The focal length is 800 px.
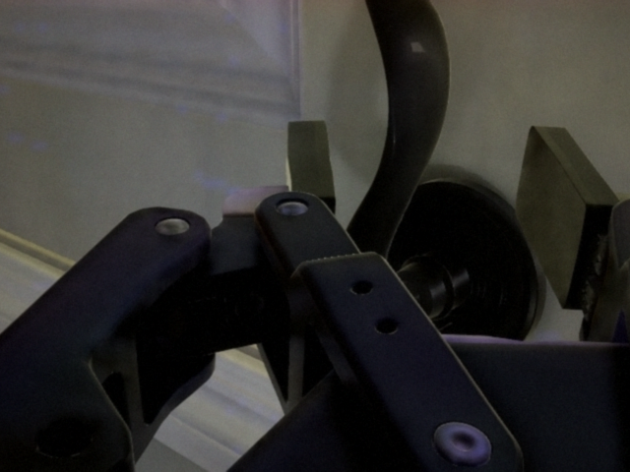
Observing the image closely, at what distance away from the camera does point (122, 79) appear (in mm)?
390

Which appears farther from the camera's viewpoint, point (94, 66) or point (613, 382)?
point (94, 66)

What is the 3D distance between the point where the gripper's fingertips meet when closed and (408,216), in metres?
0.104

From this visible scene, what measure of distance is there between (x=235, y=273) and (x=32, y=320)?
32 millimetres

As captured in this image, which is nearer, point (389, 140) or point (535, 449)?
point (535, 449)

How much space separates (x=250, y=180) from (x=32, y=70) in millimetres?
180

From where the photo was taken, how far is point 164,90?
36.8 cm

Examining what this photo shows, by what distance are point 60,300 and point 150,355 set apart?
30 millimetres

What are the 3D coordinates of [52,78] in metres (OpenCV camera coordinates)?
(-0.140, -0.084, 0.427)

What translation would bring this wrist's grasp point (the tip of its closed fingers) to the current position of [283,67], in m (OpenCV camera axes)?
(-0.036, -0.053, 0.148)

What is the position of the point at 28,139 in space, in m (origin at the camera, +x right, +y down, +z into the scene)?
(-0.164, -0.056, 0.459)

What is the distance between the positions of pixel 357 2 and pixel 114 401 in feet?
0.661

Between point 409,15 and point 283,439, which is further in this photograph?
point 409,15

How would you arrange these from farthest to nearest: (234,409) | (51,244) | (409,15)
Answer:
(51,244) → (234,409) → (409,15)

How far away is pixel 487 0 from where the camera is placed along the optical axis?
241 mm

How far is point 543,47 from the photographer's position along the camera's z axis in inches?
9.18

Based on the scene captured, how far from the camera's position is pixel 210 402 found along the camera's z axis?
38.7 centimetres

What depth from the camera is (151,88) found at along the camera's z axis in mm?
375

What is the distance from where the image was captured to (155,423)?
0.381 feet

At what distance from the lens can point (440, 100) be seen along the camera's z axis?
0.692 ft

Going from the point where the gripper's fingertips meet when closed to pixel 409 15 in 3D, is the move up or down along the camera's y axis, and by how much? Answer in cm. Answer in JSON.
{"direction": "up", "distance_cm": 4.0}

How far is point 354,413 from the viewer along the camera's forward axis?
0.088 metres

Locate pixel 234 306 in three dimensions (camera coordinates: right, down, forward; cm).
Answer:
(-1.2, 1.1, 12.2)

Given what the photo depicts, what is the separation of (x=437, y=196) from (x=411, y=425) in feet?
0.633

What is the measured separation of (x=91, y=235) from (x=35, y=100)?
8.0 centimetres

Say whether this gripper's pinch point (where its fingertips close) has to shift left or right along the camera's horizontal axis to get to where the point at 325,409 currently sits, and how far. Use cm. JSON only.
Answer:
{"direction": "left", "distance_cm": 2.2}

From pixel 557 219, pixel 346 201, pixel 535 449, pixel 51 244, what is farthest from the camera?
pixel 51 244
